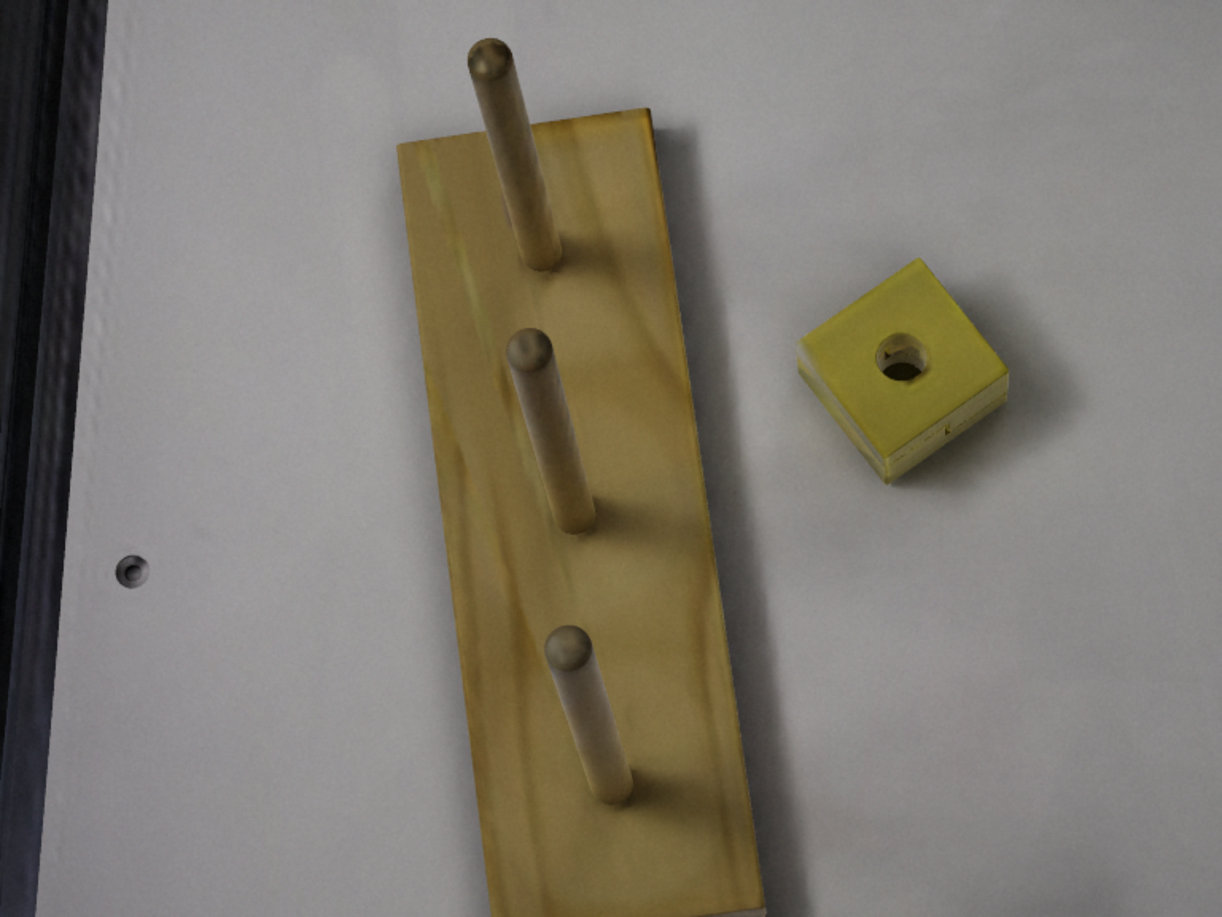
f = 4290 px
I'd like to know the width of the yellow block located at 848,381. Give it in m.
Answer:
0.05 m.
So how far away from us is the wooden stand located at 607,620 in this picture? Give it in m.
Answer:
1.39 m.
